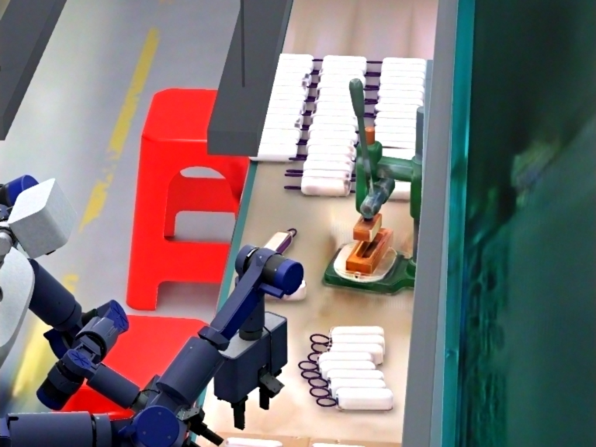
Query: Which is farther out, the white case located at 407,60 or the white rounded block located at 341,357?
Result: the white case
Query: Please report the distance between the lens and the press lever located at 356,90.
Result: roughly 4.33 m
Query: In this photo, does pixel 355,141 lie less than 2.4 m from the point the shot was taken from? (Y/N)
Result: N
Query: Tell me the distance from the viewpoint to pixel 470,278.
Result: roughly 4.62 m
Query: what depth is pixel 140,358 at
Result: roughly 4.92 m
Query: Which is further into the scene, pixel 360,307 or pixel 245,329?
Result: pixel 360,307
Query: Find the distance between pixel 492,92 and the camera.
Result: roughly 5.39 m
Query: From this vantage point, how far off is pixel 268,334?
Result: roughly 3.56 m
